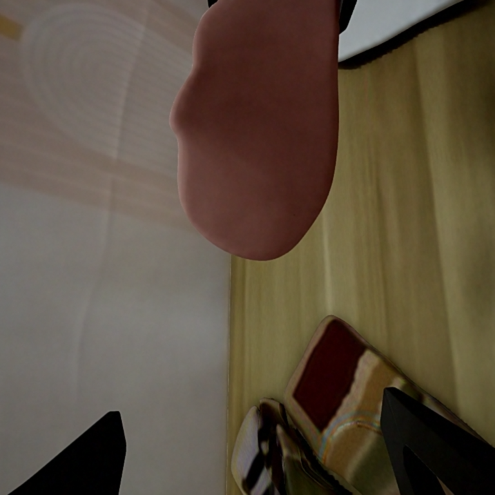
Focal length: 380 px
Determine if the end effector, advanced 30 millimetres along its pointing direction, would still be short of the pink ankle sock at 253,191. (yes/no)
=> yes
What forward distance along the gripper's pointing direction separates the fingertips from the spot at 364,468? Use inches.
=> The spot at 364,468: 3.3 inches.
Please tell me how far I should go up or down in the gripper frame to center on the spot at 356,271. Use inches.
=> The up/down move of the end effector in its own frame that lines it up with the spot at 356,271 is 1.2 inches down.
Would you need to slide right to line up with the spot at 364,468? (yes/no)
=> yes
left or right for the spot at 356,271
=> Going by the photo, right.
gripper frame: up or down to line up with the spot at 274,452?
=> In the gripper frame, pointing straight at the spot at 274,452 requires the gripper to move down.
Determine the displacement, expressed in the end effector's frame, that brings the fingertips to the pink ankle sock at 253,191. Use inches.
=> Move the gripper 0.1 inches to the right, 2.1 inches up and 1.8 inches forward.
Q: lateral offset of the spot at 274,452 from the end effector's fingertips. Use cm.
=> It's 2.2 centimetres to the right.
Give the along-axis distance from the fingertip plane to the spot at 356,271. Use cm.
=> About 16.3 centimetres, forward only.
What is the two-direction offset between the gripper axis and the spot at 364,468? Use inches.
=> Aligning the claw with the spot at 364,468 in the gripper's frame takes 2.9 inches to the right and 5.0 inches down.
